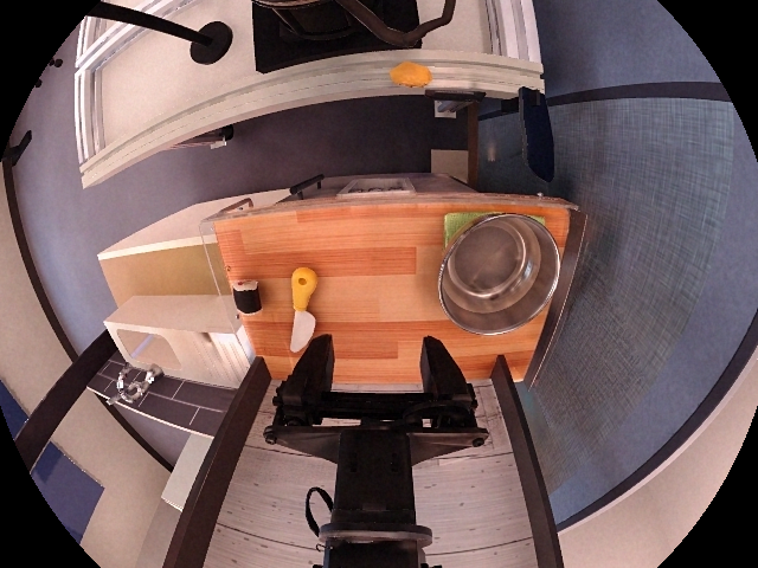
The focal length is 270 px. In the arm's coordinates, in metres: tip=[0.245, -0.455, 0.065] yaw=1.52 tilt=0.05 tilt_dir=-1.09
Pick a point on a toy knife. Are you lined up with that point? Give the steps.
Toy knife: at (300, 277)
Where the gripper would land: (383, 260)
Error right in the picture: about -0.083 m
Error up in the picture: about -0.013 m
Picture right, in the arm's axes = (cos(yaw), sin(yaw)) = (cos(1.52), sin(1.52)) = (0.051, 0.999)
Picture up, in the arm's axes = (-sin(yaw), cos(yaw)) = (-0.999, 0.051)
Move = error right * picture right + error up * picture up = -0.083 * (0.051, 0.999) + (-0.013) * (-0.999, 0.051) = (0.009, -0.084) m
Target = tip + move = (0.245, -0.455) + (0.009, -0.084) = (0.254, -0.539) m
Distance to move = sqrt(0.009^2 + (-0.084)^2) = 0.084 m
Lined up (within 0.02 m)? 0.084 >= 0.02, so no
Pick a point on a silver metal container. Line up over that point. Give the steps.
Silver metal container: at (476, 275)
Where the gripper would land: (383, 260)
Error right in the picture: about 0.097 m
Error up in the picture: about -0.010 m
Picture right, in the arm's axes = (cos(yaw), sin(yaw)) = (cos(1.52), sin(1.52)) = (0.051, 0.999)
Picture up, in the arm's axes = (-sin(yaw), cos(yaw)) = (-0.999, 0.051)
Move = error right * picture right + error up * picture up = 0.097 * (0.051, 0.999) + (-0.010) * (-0.999, 0.051) = (0.015, 0.096) m
Target = tip + move = (0.245, -0.455) + (0.015, 0.096) = (0.260, -0.359) m
Distance to move = sqrt(0.015^2 + 0.096^2) = 0.097 m
Already lined up (within 0.02 m)? 0.097 >= 0.02, so no
